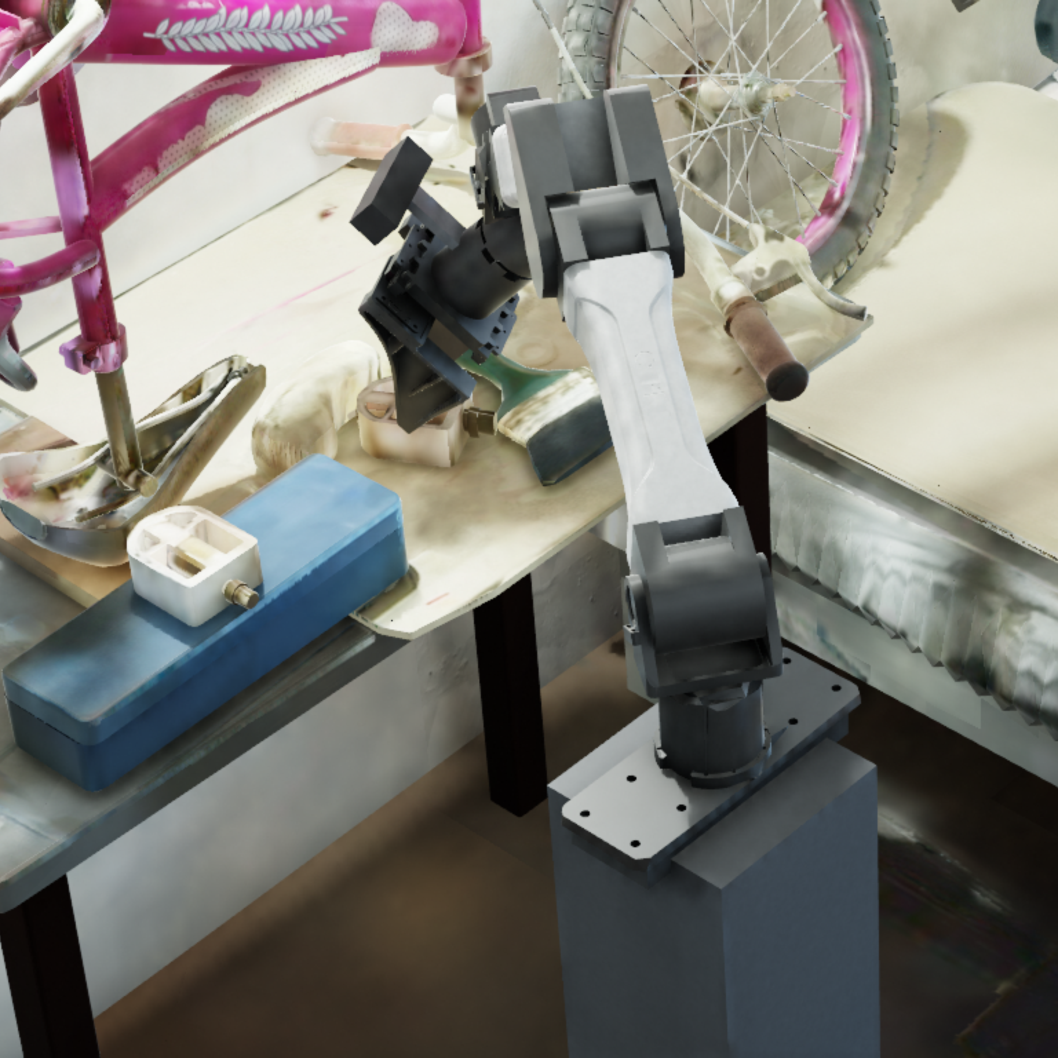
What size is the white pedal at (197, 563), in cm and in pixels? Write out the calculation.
Physical span ≈ 8.7 cm
Edge pixels: (132, 576), (258, 553)
Span in pixels = sqrt((258 - 132)^2 + (576 - 553)^2) = 128 px
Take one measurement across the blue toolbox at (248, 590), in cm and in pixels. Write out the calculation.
Physical span ≈ 31.2 cm
Edge pixels: (23, 749), (392, 490)
Span in pixels = sqrt((392 - 23)^2 + (749 - 490)^2) = 451 px
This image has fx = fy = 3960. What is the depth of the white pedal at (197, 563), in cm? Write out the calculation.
Depth = focal length * physical span / span in pixels = 3960 * 8.7 / 128 = 269.2 cm
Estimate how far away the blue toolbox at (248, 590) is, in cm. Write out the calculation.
Depth = focal length * physical span / span in pixels = 3960 * 31.2 / 451 = 274.0 cm
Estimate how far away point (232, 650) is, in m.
2.651
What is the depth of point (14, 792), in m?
2.616
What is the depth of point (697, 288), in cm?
302.8
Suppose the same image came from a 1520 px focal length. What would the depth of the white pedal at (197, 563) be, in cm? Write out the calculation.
Depth = focal length * physical span / span in pixels = 1520 * 8.7 / 128 = 103.3 cm
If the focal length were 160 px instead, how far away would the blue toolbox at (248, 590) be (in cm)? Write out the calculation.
Depth = focal length * physical span / span in pixels = 160 * 31.2 / 451 = 11.1 cm
